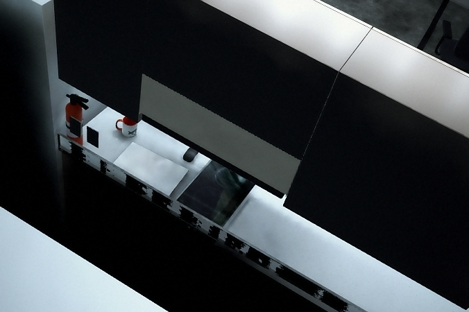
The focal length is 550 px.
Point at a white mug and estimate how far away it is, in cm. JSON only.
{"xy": [130, 131], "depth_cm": 307.6}
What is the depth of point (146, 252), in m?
3.390
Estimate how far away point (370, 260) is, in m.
2.945
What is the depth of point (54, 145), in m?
3.056
